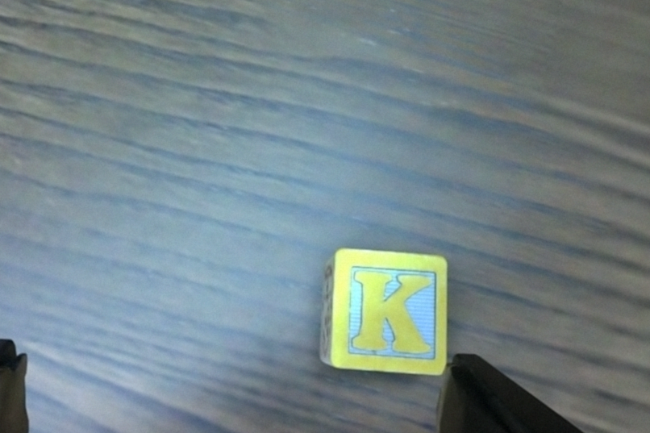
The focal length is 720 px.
Compared with the jaws, is the yellow letter cube at (366, 322) on the left or the right?
right

depth from camera for the yellow letter cube at (366, 322)
Round it.
approximately 18cm

does the spot at (287, 13) fall within 8cm of gripper tips
Write 1 for yes and 0 for no.
0

What's the lateral misalignment of the spot at (599, 373) relative to the jaws? Round it.
right by 10cm

